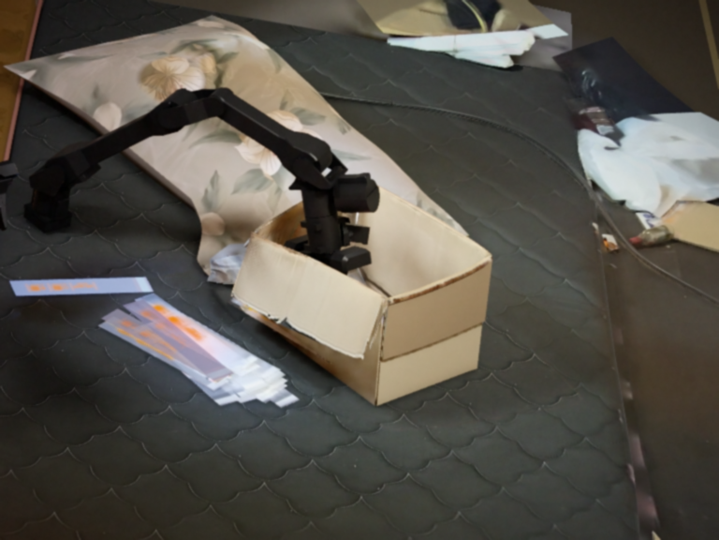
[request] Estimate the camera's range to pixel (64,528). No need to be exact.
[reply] 3.8 m
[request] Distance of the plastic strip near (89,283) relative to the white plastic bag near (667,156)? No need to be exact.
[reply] 1.4 m
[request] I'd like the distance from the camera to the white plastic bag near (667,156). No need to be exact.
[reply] 5.3 m
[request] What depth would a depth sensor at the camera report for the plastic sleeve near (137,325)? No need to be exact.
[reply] 4.3 m
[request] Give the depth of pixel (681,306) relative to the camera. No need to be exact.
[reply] 4.9 m
